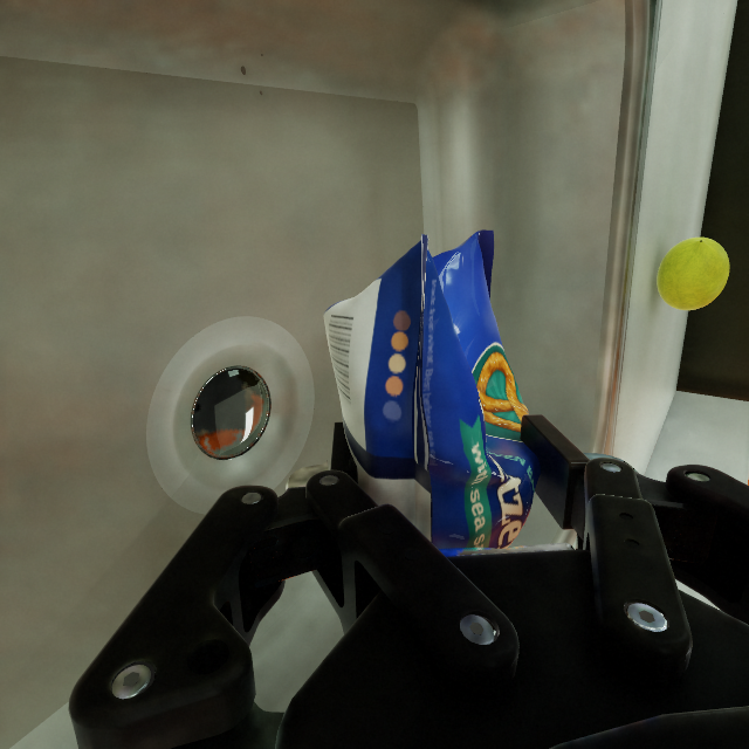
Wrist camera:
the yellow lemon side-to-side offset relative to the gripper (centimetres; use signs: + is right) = +24.3
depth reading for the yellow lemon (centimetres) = 38.0
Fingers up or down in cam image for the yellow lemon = up
